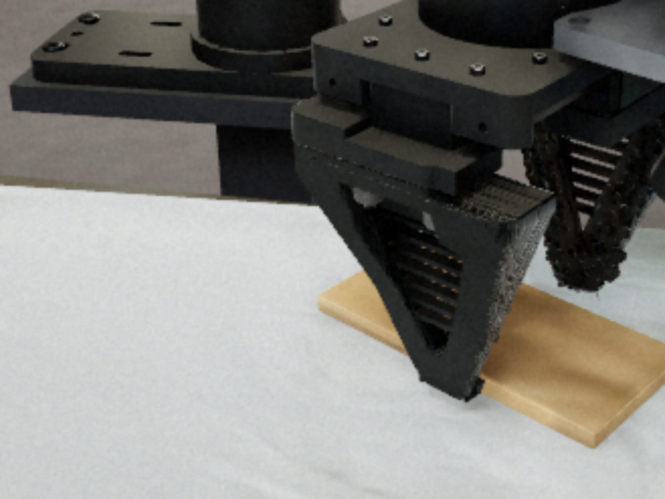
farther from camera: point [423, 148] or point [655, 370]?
point [655, 370]
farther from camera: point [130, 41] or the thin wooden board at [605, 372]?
point [130, 41]
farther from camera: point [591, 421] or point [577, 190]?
point [577, 190]
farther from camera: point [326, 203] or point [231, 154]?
point [231, 154]
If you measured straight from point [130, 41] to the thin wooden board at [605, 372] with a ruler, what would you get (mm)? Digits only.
288
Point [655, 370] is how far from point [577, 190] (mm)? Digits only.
63
